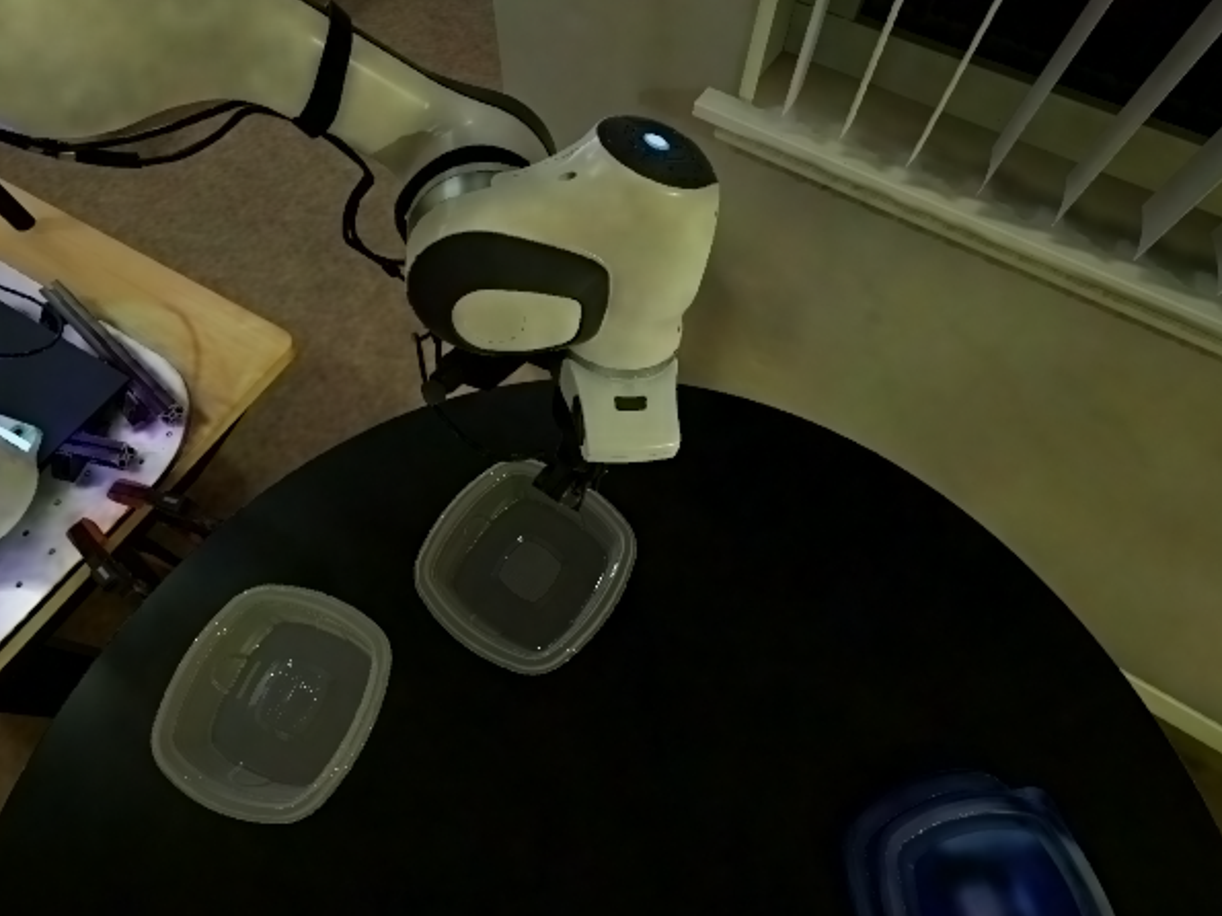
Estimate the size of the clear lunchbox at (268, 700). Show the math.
True size ≈ 17.4 cm
Edge pixels: (183, 658), (361, 747)
Size in the image = √((361 - 183)² + (747 - 658)²) = 199 px
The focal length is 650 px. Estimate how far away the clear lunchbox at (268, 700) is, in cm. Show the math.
Depth = focal length × true size / size in the image = 650 × 17.4 / 199 = 56.8 cm
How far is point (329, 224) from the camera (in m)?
1.888
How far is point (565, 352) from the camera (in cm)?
43.1
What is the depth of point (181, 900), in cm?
53.3
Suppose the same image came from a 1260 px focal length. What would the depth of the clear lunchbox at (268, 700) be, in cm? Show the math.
Depth = focal length × true size / size in the image = 1260 × 17.4 / 199 = 110.2 cm
